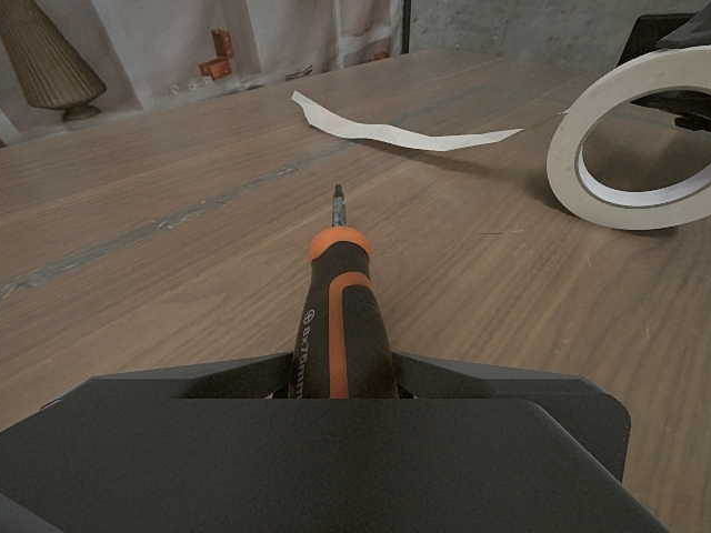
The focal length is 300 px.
Query: Work out how far the spot at pixel (499, 119) is from the camera's viewpoint. Report lengths in mm. Say it as you would aloud.
Result: four hundred fifteen millimetres
Query: What's the as-the-crow-flies distance from the white masking tape near (706, 70) to the spot at pixel (134, 368), in mm? Say it as you would aloud.
Result: three hundred fifty-five millimetres
Query: The spot at pixel (61, 371) vs the white masking tape near (706, 70): is the first one nearer the camera?
Result: yes
Query: Estimate depth: the spot at pixel (616, 348). Report lengths in mm. Say it as you would aloud.
Result: one hundred seventy-one millimetres
Query: Which of the spot at pixel (519, 193) and the spot at pixel (134, 368) is at the front, depth-wise?
Result: the spot at pixel (134, 368)
Query: the depth at the spot at pixel (260, 120), in mm? Say it as you would aloud.
Result: three hundred ninety-eight millimetres
